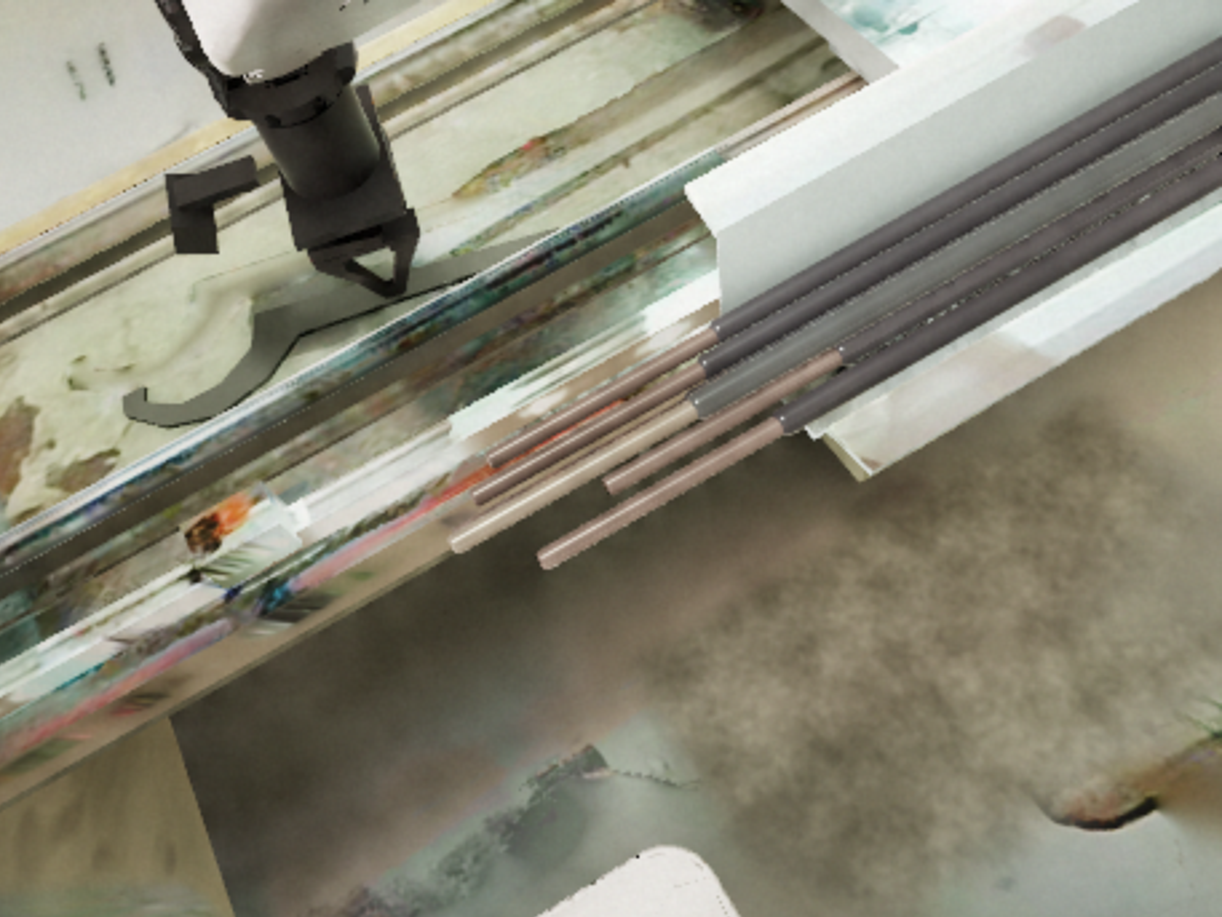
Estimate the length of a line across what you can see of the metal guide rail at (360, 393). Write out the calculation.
Physical size: about 5.5 cm
Endpoints: (337, 351), (376, 422)
Size in the image = sqrt((376 - 337)^2 + (422 - 351)^2) = 81 px
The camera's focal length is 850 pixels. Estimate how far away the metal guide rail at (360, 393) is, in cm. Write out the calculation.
Distance = focal length * physical size / size in the image = 850 * 5.5 / 81 = 57.7 cm
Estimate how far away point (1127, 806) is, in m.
1.00
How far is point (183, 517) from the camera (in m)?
0.56
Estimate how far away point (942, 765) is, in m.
1.05
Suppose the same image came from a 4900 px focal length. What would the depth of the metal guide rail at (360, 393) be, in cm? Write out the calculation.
Distance = focal length * physical size / size in the image = 4900 * 5.5 / 81 = 332.7 cm
